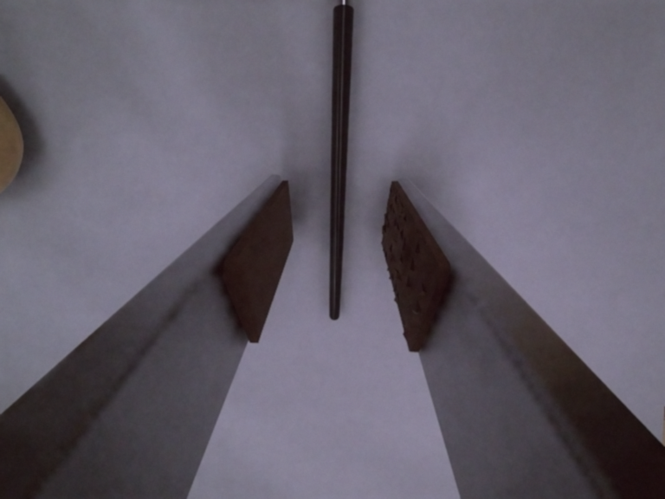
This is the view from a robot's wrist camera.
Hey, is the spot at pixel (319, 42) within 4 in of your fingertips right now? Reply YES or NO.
YES.

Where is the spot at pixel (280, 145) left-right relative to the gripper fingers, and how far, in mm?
Just about 21 mm left.

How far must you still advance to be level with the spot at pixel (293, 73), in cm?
Still 1.2 cm.

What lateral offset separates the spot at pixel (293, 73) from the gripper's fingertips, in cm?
Estimate: 1.5 cm left.

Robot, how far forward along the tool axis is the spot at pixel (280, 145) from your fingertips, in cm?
1.0 cm more.

